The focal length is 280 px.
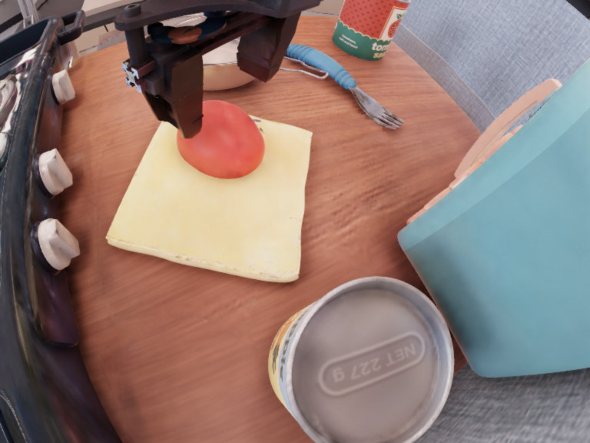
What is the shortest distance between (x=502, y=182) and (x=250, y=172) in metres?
0.13

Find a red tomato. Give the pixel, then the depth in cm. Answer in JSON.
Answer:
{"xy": [210, 153], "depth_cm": 14.4}

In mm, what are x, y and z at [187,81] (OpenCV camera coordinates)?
(-38, -50, 86)

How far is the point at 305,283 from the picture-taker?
14.8cm

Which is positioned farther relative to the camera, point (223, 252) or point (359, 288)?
point (223, 252)

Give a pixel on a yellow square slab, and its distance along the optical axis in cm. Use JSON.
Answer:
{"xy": [180, 202], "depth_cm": 14.6}

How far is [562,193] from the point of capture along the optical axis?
0.06 m

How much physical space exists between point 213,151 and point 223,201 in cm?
2.9

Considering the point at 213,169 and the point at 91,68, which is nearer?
the point at 213,169

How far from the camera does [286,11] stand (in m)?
0.07

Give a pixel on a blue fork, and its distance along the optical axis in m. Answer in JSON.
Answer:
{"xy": [314, 55], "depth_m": 0.218}

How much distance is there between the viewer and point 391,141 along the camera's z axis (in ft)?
0.70

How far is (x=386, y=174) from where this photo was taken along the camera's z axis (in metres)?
0.19

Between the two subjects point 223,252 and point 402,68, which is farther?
point 402,68

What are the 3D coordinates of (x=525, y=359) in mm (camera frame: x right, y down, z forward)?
(104, 62, 84)

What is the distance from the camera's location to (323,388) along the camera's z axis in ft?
0.27

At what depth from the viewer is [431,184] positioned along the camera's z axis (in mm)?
201

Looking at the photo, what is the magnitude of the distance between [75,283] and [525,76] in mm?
466

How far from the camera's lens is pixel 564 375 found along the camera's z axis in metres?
0.07

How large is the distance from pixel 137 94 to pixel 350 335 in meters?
0.23
